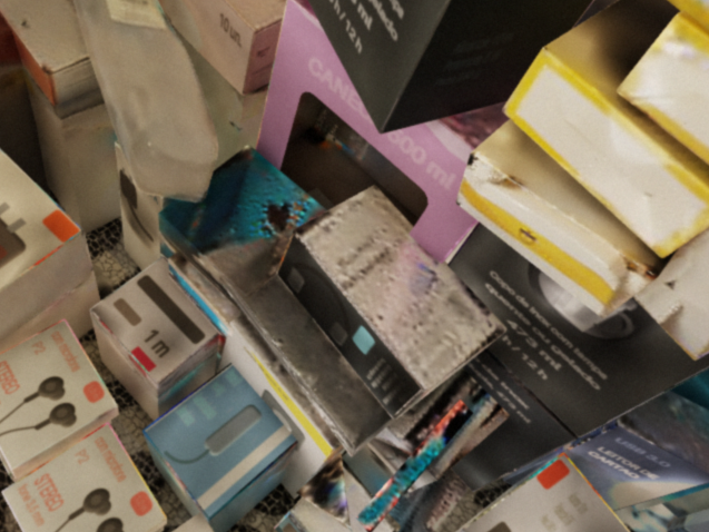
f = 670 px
* **depth to pixel (563, 474):** 0.498 m.
* **point-to-point distance pixel (153, 331)–pixel (187, 413):** 0.063 m.
* **pixel (336, 29) camera distance:** 0.346 m.
* **deeper object, pixel (352, 154) vs pixel (540, 356):** Pixel (352, 154).
